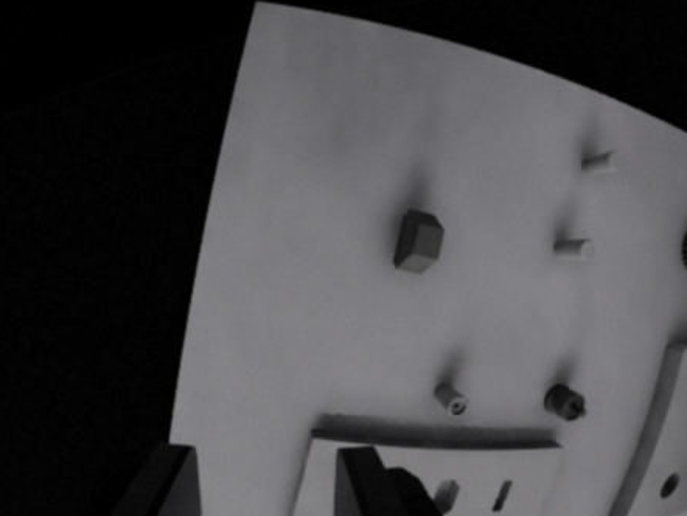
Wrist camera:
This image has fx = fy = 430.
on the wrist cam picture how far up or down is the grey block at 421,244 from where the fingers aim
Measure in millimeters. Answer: Up 48 mm.
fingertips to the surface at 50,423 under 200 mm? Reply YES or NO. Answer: YES.
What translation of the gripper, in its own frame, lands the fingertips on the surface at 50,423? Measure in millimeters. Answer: Left 99 mm, then down 33 mm, then forward 89 mm.
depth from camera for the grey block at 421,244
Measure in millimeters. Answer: Roughly 127 mm.
